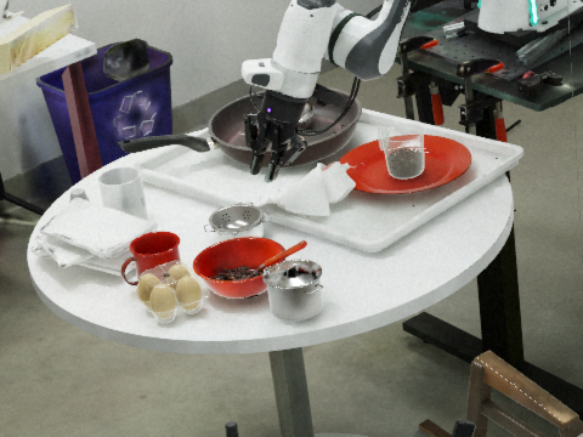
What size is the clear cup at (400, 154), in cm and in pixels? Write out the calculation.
Physical size ≈ 11.0 cm
Edges: (400, 123), (400, 178)
Apparent size = 178 - 123 = 55 px
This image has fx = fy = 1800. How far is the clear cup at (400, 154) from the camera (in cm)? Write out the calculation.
Depth = focal length * physical size / apparent size = 1800 * 11.0 / 55 = 360.0 cm
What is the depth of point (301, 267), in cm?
301.2
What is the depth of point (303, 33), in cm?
308.5
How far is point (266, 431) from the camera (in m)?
4.008
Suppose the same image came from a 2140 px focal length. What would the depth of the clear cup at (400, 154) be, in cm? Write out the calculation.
Depth = focal length * physical size / apparent size = 2140 * 11.0 / 55 = 428.0 cm
